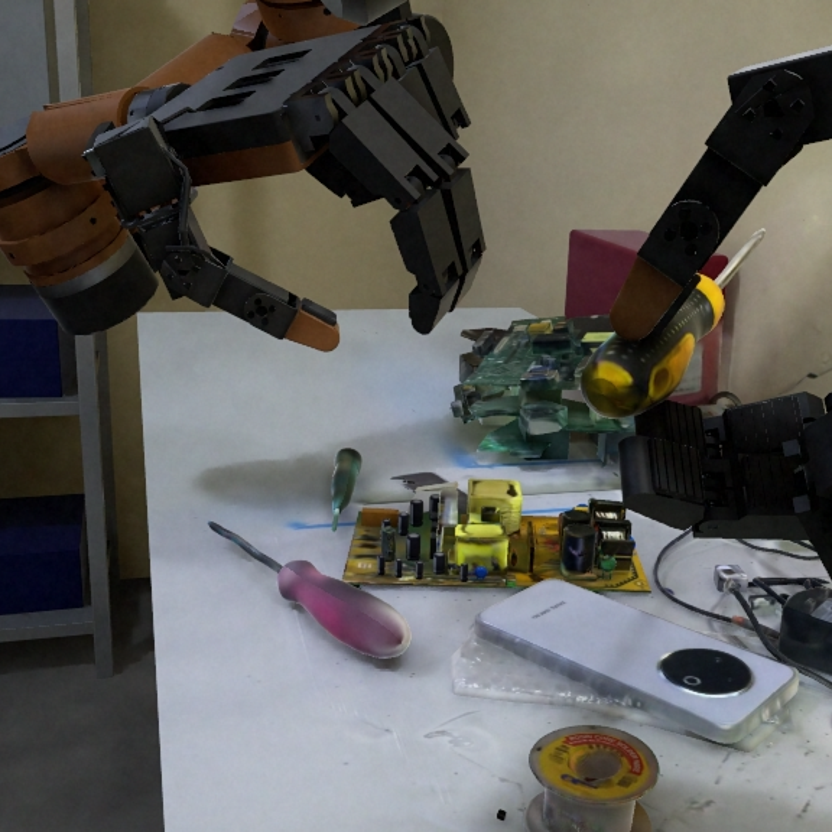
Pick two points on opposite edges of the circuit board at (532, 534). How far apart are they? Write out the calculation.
Actual span ~ 19.9 cm
Edges: (354, 529), (632, 537)
Apparent span = sqrt((632 - 354)**2 + (537 - 529)**2) = 278 px
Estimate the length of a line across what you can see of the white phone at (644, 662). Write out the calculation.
Actual span ~ 17.4 cm
Edges: (491, 606), (776, 711)
Apparent span = sqrt((776 - 491)**2 + (711 - 606)**2) = 304 px
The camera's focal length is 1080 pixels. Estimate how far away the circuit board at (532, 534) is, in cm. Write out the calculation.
Depth = focal length * actual span / apparent span = 1080 * 19.9 / 278 = 77.3 cm
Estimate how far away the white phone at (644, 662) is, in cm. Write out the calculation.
Depth = focal length * actual span / apparent span = 1080 * 17.4 / 304 = 61.8 cm
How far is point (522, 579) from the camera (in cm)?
70.9
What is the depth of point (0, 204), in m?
0.72
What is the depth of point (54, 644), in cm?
211.9
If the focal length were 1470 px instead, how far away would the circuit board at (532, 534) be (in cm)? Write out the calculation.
Depth = focal length * actual span / apparent span = 1470 * 19.9 / 278 = 105.2 cm
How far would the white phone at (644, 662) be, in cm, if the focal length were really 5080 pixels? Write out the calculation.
Depth = focal length * actual span / apparent span = 5080 * 17.4 / 304 = 290.8 cm
